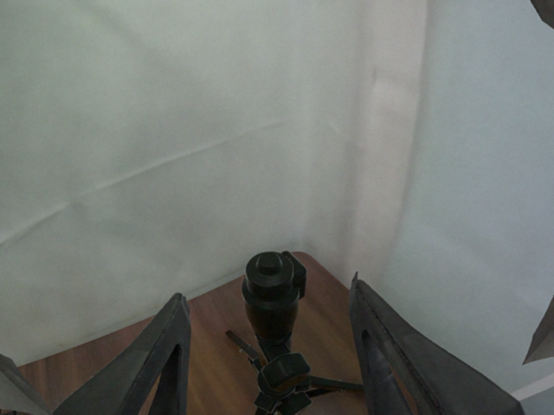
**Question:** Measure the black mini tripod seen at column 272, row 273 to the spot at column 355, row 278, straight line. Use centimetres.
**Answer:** approx. 3.9 centimeters

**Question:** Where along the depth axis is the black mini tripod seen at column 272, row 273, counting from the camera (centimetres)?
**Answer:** approx. 7.6 centimeters

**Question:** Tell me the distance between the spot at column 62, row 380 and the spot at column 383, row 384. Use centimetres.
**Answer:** approx. 32.2 centimeters

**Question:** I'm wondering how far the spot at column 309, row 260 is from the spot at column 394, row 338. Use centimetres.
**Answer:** approx. 28.3 centimeters

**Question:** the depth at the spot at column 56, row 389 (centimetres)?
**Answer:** approx. 17.9 centimeters

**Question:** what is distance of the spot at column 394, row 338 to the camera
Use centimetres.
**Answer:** approx. 6.4 centimeters

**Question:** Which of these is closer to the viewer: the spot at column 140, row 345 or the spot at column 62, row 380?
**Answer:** the spot at column 140, row 345

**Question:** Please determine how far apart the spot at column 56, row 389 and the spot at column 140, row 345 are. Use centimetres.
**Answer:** approx. 28.1 centimeters

